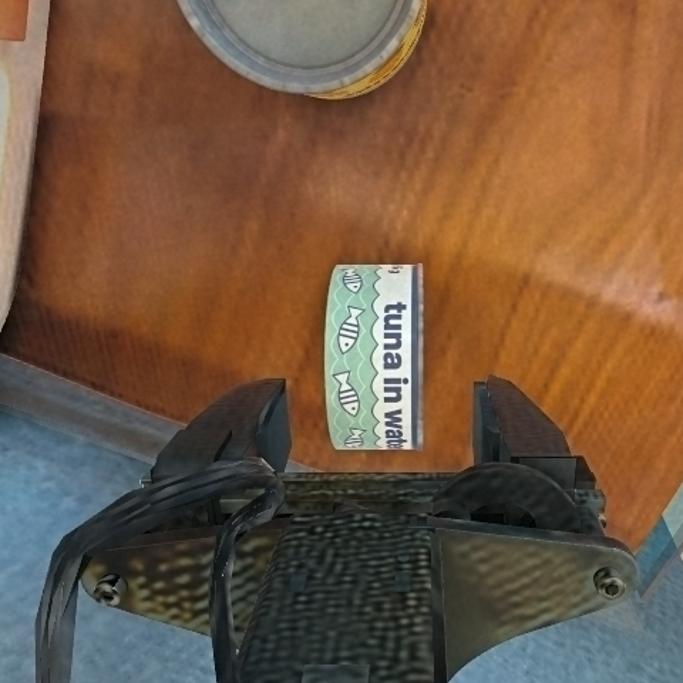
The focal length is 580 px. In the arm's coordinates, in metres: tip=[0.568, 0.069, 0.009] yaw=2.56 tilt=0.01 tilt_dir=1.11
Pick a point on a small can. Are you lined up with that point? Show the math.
Small can: at (384, 384)
Going straight down, the gripper lands at: (384, 397)
Gap right in the picture ≈ 0.001 m
Gap up in the picture ≈ 0.004 m
Picture right, in the arm's axes = (cos(yaw), sin(yaw)) = (cos(2.56), sin(2.56)) = (-0.836, 0.549)
Picture up, in the arm's axes = (-sin(yaw), cos(yaw)) = (-0.549, -0.836)
Move = gap right * picture right + gap up * picture up = 0.001 * (-0.836, 0.549) + 0.004 * (-0.549, -0.836) = (-0.003, -0.003) m
Target = tip + move = (0.568, 0.069) + (-0.003, -0.003) = (0.565, 0.066) m
Distance to move = sqrt((-0.003)^2 + (-0.003)^2) = 0.004 m
Lined up (within 0.02 m)? 0.004 < 0.02, so yes
